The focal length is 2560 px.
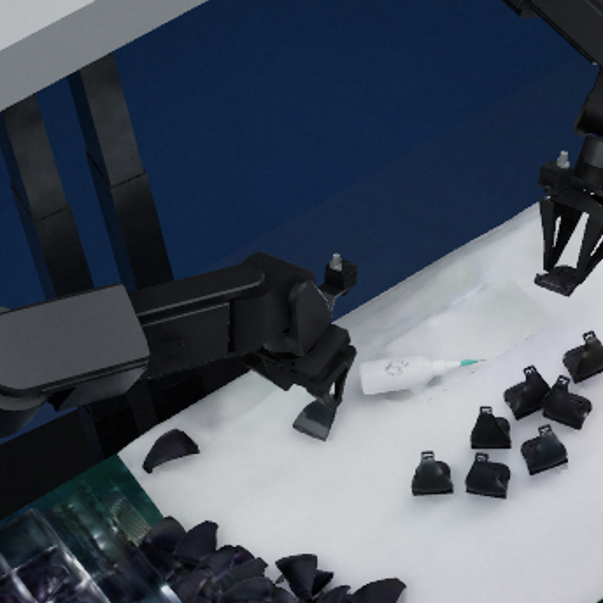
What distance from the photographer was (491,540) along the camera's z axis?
8.551 ft

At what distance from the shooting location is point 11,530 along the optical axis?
2.678 m

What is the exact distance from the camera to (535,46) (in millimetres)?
4295

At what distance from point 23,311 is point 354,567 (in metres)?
0.478

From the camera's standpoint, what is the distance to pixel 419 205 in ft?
13.382

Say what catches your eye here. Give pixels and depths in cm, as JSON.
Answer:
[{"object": "white glue bottle", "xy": [393, 368], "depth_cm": 273.2}]

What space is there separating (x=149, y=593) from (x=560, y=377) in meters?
0.478

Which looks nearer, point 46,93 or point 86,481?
point 86,481

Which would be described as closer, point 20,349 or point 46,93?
point 20,349

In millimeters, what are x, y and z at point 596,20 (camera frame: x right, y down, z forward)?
(306, -291, 2660)

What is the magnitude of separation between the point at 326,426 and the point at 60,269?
38.9 cm

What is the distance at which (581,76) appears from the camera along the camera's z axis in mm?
4228

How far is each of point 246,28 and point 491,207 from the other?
24.88 inches

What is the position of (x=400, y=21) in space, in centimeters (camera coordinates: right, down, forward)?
(16.9, -47.8, 438.3)

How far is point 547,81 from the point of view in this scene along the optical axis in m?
4.231

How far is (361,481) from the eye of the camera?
8.797 feet

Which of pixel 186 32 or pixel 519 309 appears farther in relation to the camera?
pixel 186 32

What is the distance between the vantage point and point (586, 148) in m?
2.668
